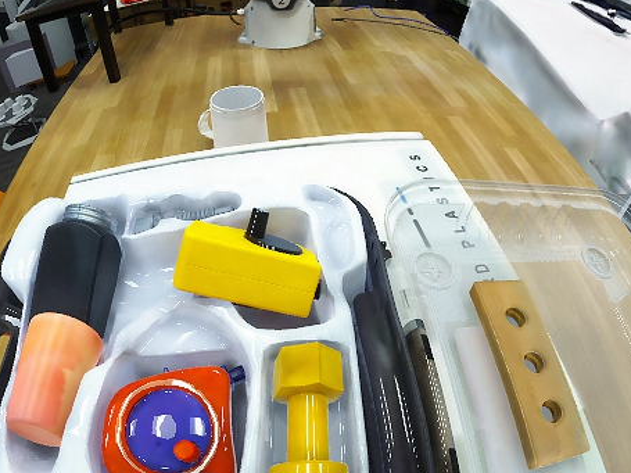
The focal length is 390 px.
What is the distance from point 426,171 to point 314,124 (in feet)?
0.931

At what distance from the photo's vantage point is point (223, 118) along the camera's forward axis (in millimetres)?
440

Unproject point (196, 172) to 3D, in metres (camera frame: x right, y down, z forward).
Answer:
(-0.096, -0.053, 0.307)

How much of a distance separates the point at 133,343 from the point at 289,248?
8.3 cm

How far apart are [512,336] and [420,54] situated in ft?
2.498

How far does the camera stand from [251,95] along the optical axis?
1.570ft

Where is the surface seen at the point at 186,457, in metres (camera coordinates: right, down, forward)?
(-0.043, 0.074, 0.114)

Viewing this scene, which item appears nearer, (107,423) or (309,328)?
(107,423)

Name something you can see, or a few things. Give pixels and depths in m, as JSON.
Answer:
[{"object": "orange cup", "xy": [50, 408], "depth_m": 0.123}, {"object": "white mug", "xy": [241, 106], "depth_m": 0.495}, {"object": "dark stand", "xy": [89, 0], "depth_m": 0.545}, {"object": "red toy", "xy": [149, 429], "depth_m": 0.125}, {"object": "silver-topped black container", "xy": [75, 280], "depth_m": 0.165}, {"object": "brown wooden block", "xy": [520, 389], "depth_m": 0.179}]

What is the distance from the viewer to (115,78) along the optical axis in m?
0.679

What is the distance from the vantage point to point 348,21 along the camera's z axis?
93.9 cm

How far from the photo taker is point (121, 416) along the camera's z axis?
0.422 ft

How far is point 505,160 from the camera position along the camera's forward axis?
21.13 inches

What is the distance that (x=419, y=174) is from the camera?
0.319 meters

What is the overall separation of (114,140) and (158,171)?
1.005 feet

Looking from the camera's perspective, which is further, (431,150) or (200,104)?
(200,104)

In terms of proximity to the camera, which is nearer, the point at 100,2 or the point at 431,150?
the point at 431,150

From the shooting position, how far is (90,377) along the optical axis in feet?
0.458
